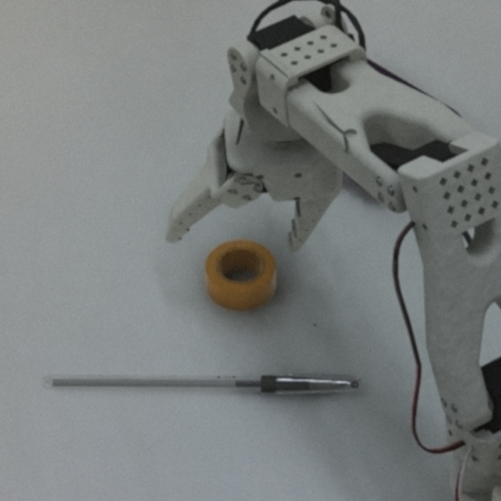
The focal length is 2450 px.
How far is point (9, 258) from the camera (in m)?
1.47
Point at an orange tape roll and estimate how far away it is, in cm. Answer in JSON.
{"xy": [248, 291], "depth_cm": 143.0}
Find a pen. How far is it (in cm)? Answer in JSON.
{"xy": [269, 382], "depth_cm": 139.6}
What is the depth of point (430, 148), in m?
1.22
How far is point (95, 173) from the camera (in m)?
1.51
